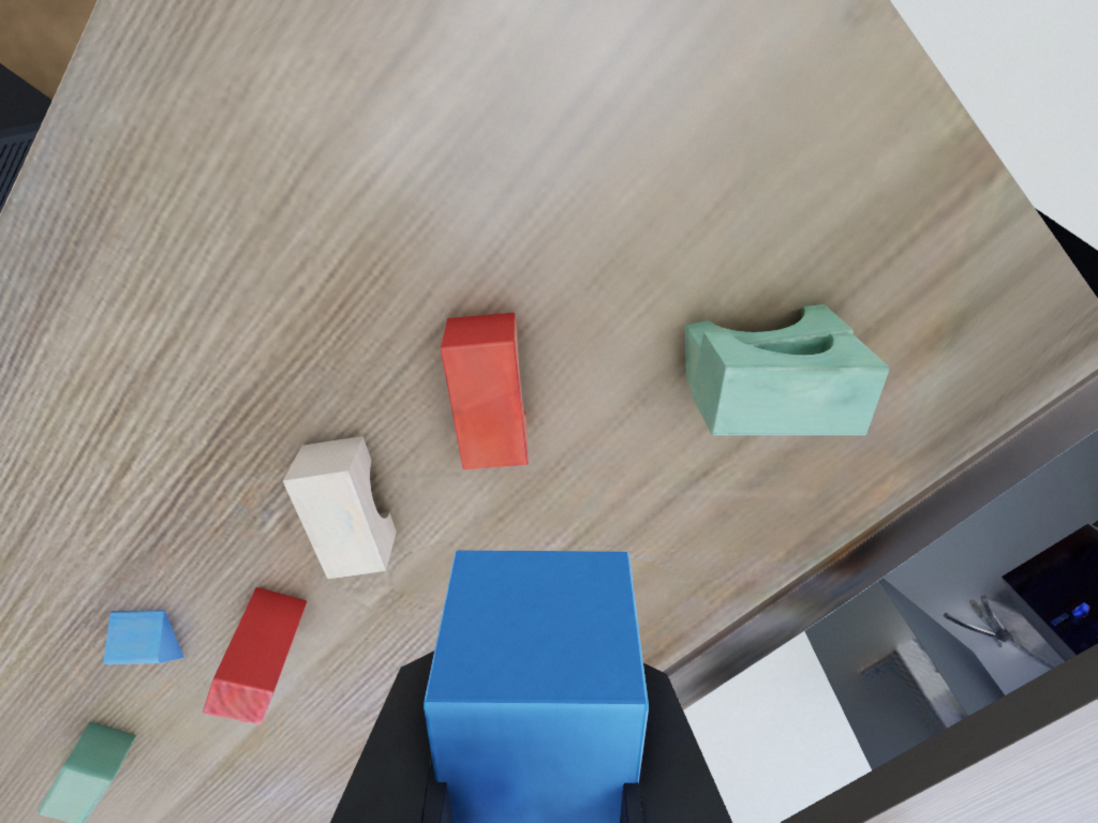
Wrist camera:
Question: From this vantage point, how far off is the red arch block @ (x=493, y=413)? (Unit: m)
Answer: About 0.265 m.

Question: The red arch block @ (x=493, y=413) length? (Unit: m)
Answer: About 0.066 m, I think.

Question: Depth to the natural wood arch block @ (x=345, y=539), please. (Unit: m)
Answer: Its depth is about 0.298 m.

